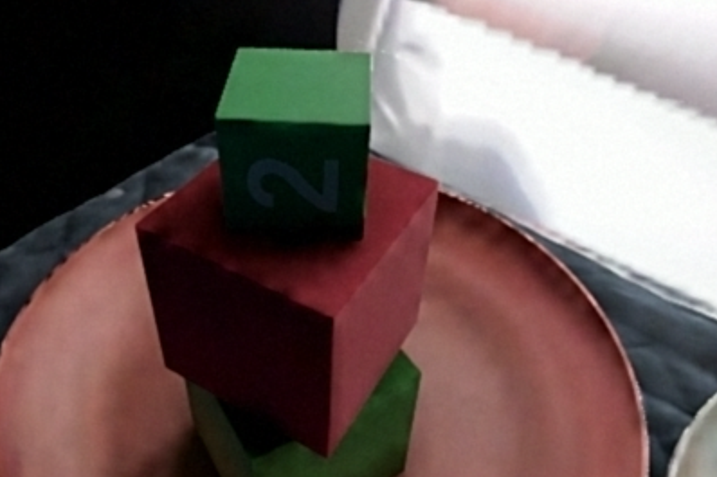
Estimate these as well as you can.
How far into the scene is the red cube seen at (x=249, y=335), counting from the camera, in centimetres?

14.3 cm.

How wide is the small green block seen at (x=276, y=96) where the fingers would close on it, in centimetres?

2.8 cm.

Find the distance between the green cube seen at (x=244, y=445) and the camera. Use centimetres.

15.8 cm.

